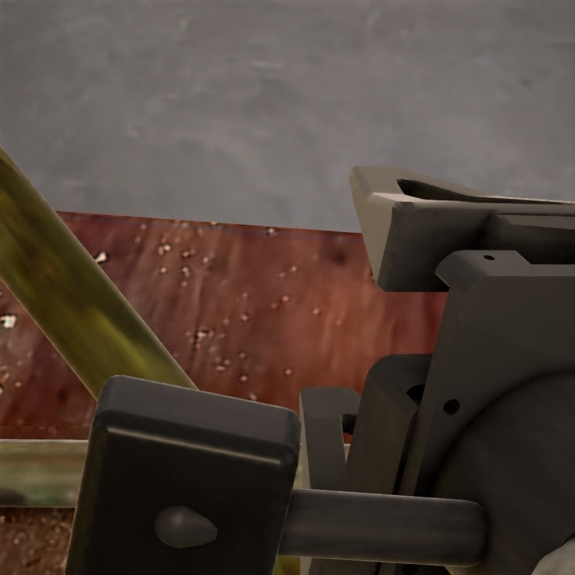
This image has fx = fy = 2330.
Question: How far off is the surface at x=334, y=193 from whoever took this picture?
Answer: 2.1 m

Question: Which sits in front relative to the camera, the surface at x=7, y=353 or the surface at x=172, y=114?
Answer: The surface at x=7, y=353

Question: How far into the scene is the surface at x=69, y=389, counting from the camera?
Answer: 1.0 m

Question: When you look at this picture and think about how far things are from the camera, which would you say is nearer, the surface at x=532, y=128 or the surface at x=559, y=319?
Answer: The surface at x=559, y=319

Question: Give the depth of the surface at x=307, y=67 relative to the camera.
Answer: 2.2 m

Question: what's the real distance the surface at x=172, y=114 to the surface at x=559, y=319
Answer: 1.7 m

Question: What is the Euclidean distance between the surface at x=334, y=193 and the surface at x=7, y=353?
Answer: 1.1 m

